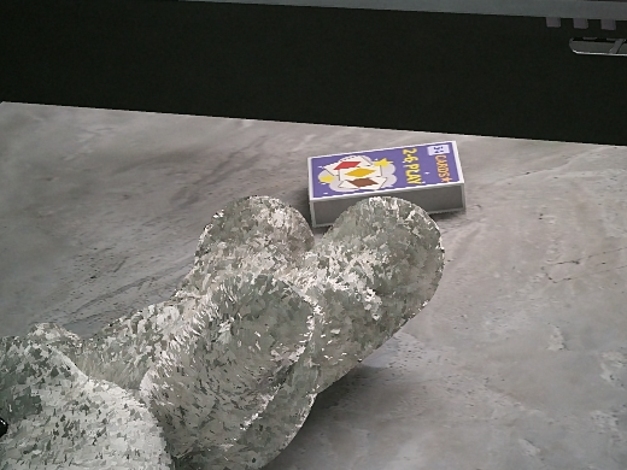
How far does the camera sit from the mottled teddy bear @ (107, 434) (m)? Return JSON.

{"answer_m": 0.778}

How far into the scene is point (423, 158), counting from the camera (m)? Return JSON.

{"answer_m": 1.104}

How far is point (103, 50) from where the picture was taken (m)? Return JSON.

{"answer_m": 0.485}

What's the range from the camera to point (549, 222) (m)? Return JSON.

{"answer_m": 1.058}

Work out how far point (164, 277) is from the camera's viewpoint. (Unit: m) Return JSON.

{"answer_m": 1.054}

How far back from the lens is point (160, 187) (m)? Return JSON.

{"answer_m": 1.152}

At what distance from the camera does point (522, 217) appear (m)? Return JSON.

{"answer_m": 1.066}

What's the distance to point (234, 133) from the camera position (m)? Return JSON.

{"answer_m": 1.206}

